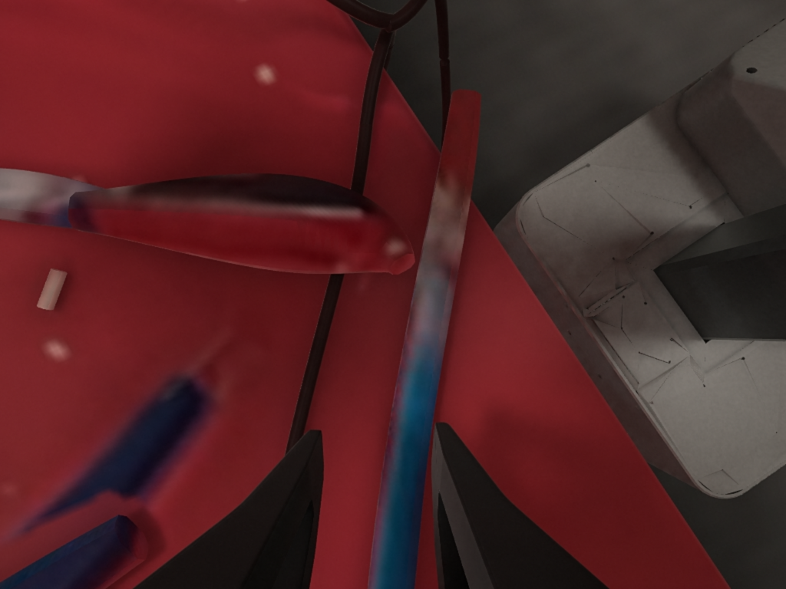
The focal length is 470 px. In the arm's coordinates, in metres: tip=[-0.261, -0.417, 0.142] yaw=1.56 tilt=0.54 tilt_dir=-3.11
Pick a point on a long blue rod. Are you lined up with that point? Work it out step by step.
Long blue rod: at (407, 455)
Where the gripper would land: (383, 414)
Error right in the picture ≈ 0.008 m
Error up in the picture ≈ -0.011 m
Picture right, in the arm's axes = (cos(yaw), sin(yaw)) = (cos(1.56), sin(1.56)) = (0.011, 1.000)
Picture up, in the arm's axes = (-sin(yaw), cos(yaw)) = (-1.000, 0.011)
Move = error right × picture right + error up × picture up = 0.008 × (0.011, 1.000) + (-0.011) × (-1.000, 0.011) = (0.011, 0.008) m
New position = tip + move = (-0.261, -0.417) + (0.011, 0.008) = (-0.250, -0.409) m
Distance to move = √(0.011² + 0.008²) = 0.014 m
Lined up (within 0.02 m)? 0.014 < 0.02, so yes
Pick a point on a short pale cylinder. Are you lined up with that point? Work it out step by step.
Short pale cylinder: at (49, 290)
Where the gripper would land: (383, 414)
Error right in the picture ≈ -0.108 m
Error up in the picture ≈ 0.038 m
Picture right, in the arm's axes = (cos(yaw), sin(yaw)) = (cos(1.56), sin(1.56)) = (0.011, 1.000)
Picture up, in the arm's axes = (-sin(yaw), cos(yaw)) = (-1.000, 0.011)
Move = error right × picture right + error up × picture up = -0.108 × (0.011, 1.000) + 0.038 × (-1.000, 0.011) = (-0.039, -0.108) m
New position = tip + move = (-0.261, -0.417) + (-0.039, -0.108) = (-0.300, -0.525) m
Distance to move = √((-0.039)² + (-0.108)²) = 0.115 m
Lined up (within 0.02 m)? 0.115 ≥ 0.02, so no
